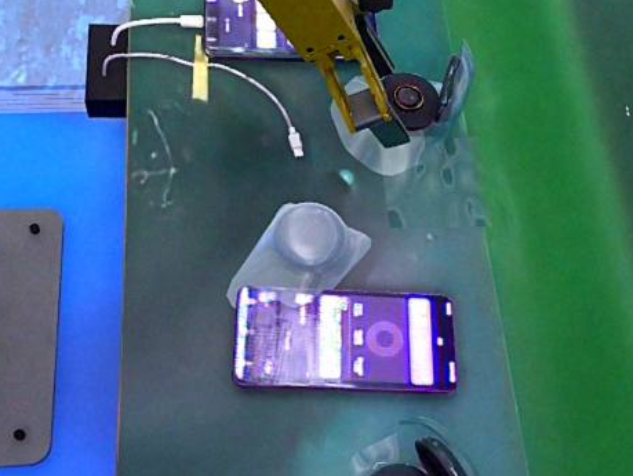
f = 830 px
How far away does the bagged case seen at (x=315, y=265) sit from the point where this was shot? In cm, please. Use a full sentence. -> The bagged case seen at (x=315, y=265) lies at roughly 62.1 centimeters from the camera.
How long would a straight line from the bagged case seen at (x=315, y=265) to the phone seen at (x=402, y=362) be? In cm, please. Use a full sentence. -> From the bagged case seen at (x=315, y=265) to the phone seen at (x=402, y=362) it is 9.7 centimeters.
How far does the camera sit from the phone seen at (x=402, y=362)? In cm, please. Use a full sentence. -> From where the picture was taken, the phone seen at (x=402, y=362) is about 61.1 centimeters away.
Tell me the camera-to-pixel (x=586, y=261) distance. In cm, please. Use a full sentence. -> Pixel (x=586, y=261) lies at roughly 67.9 centimeters from the camera.
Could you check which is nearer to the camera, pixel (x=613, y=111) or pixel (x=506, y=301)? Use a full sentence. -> When pixel (x=613, y=111) and pixel (x=506, y=301) are compared by distance to the camera, the closer is pixel (x=506, y=301).
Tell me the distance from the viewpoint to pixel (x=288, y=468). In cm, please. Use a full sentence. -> Pixel (x=288, y=468) lies at roughly 57.9 centimeters from the camera.
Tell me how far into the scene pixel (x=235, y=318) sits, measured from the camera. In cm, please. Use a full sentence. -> Pixel (x=235, y=318) has a depth from the camera of 62.7 centimeters.
